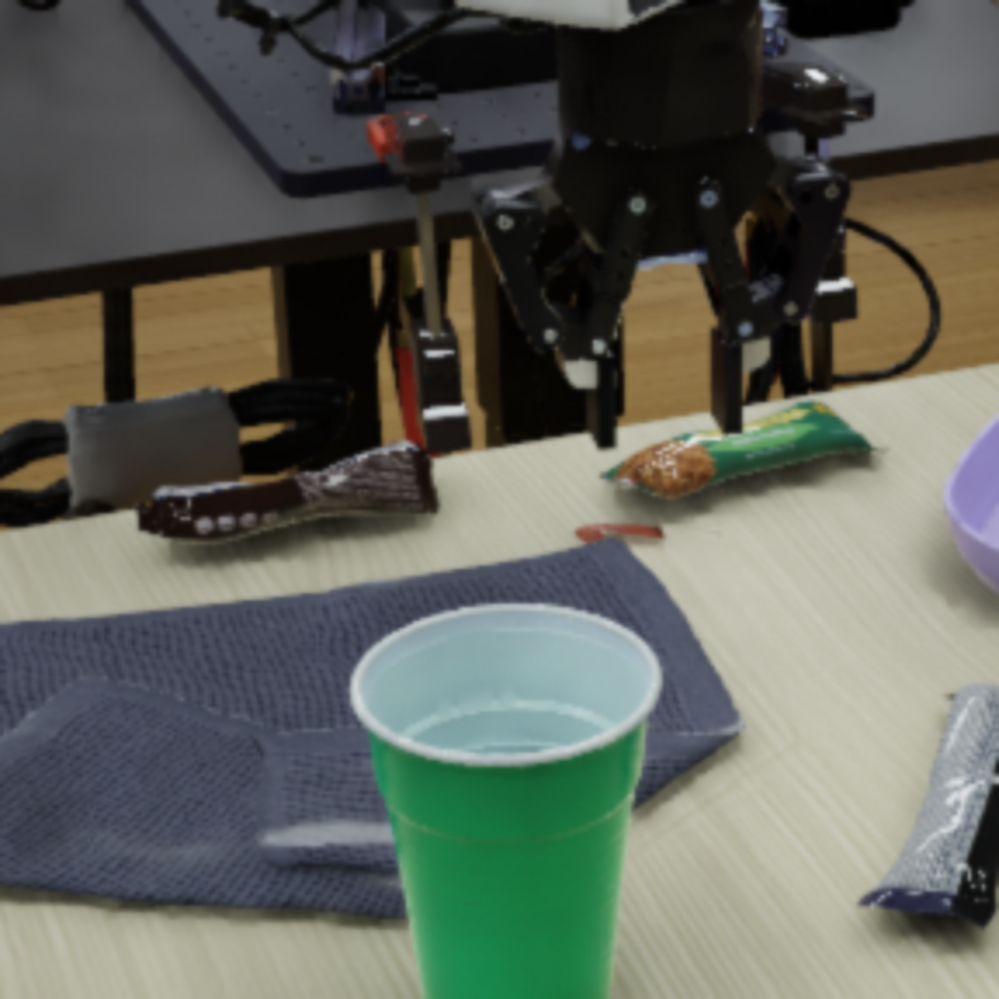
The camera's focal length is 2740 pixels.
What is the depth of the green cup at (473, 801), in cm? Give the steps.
Actual size ≈ 7.3 cm
Edge pixels: (385, 801), (633, 801)
Apparent size = 633 - 385 = 248 px
Depth = focal length × actual size / apparent size = 2740 × 7.3 / 248 = 80.7 cm
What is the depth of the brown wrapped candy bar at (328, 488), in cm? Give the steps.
Actual size ≈ 12.4 cm
Edge pixels: (139, 514), (433, 475)
Apparent size = √((433 - 139)² + (514 - 475)²) = 297 px
Depth = focal length × actual size / apparent size = 2740 × 12.4 / 297 = 114.4 cm
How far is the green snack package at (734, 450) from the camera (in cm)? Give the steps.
Actual size ≈ 11.3 cm
Edge pixels: (603, 478), (849, 426)
Apparent size = √((849 - 603)² + (478 - 426)²) = 251 px
Depth = focal length × actual size / apparent size = 2740 × 11.3 / 251 = 123.4 cm
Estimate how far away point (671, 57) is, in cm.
93.8
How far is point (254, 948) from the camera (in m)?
0.89
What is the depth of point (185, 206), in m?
1.25
